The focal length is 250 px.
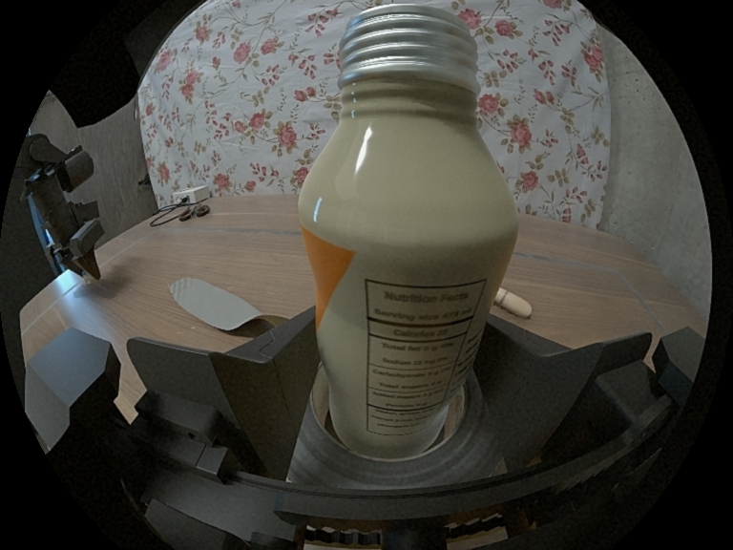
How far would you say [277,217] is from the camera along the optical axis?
19.61 inches

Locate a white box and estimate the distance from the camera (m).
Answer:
(193, 192), 0.662 m

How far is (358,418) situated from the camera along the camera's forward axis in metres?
0.09

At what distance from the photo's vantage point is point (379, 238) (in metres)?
0.04

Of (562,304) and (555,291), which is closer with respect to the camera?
(562,304)

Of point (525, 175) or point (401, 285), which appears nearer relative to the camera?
point (401, 285)

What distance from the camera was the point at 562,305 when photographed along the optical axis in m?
0.24

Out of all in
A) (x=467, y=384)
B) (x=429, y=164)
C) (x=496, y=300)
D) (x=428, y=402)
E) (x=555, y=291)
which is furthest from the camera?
(x=555, y=291)

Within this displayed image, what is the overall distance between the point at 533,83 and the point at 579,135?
0.590 ft

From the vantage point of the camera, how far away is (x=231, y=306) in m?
0.24

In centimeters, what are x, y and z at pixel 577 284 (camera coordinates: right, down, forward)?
(30.4, 1.3, 27.6)

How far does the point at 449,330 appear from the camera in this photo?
0.187ft

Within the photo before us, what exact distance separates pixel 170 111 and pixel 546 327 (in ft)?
3.78

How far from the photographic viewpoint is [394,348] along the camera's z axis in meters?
0.06

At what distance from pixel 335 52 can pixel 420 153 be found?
2.181 feet

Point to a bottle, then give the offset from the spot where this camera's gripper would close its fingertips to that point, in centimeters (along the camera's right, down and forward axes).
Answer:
(406, 96), offset (-0.3, -5.4, -6.9)

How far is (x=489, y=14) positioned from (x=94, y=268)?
3.197 ft

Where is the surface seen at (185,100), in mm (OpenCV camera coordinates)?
(-602, -579, 549)

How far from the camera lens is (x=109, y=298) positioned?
25.1cm
